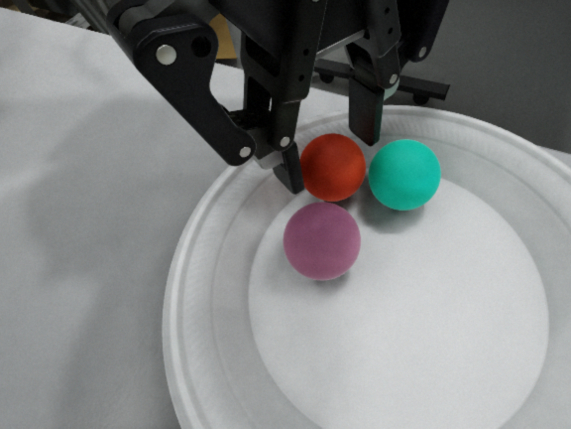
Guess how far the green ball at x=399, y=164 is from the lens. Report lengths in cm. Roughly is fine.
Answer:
I'd say 16 cm.
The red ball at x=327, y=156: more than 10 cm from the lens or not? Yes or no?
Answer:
Yes.
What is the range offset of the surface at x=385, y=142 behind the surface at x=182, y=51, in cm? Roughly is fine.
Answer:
12 cm behind.
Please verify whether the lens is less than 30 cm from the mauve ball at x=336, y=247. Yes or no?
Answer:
Yes.
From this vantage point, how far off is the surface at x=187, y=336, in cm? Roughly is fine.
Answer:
Somewhere near 15 cm.
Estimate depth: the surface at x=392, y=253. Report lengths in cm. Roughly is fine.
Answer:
Looks like 18 cm.
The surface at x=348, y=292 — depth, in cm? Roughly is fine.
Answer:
Around 17 cm.
